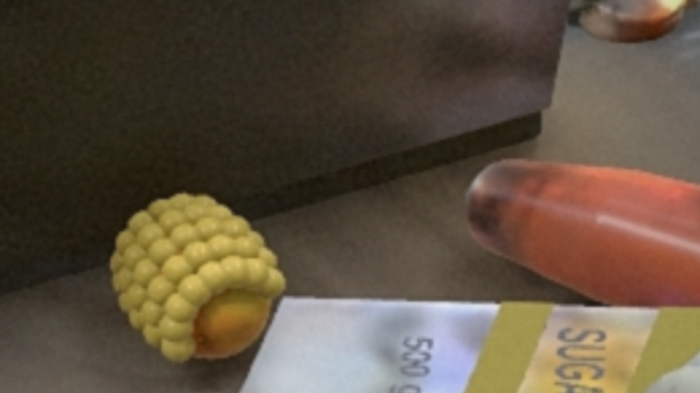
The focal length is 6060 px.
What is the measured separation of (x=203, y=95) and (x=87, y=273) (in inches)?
3.67

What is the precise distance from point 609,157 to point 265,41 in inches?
7.09

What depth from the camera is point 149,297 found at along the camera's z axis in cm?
226.0

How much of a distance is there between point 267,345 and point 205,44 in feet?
0.423

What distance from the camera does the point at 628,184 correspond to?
7.469 feet

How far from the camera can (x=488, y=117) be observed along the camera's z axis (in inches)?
93.69

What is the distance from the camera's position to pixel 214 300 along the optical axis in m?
2.246

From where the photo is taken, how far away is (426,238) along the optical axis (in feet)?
7.701

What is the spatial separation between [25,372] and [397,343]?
15.5 centimetres

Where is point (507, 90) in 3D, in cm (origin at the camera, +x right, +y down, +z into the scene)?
(6.2, -4.2, 237.3)

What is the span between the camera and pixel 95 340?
7.520 feet

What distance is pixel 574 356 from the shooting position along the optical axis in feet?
7.201

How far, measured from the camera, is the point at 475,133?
7.846 ft

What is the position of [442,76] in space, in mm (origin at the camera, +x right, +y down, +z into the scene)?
(36, -46, 2348)
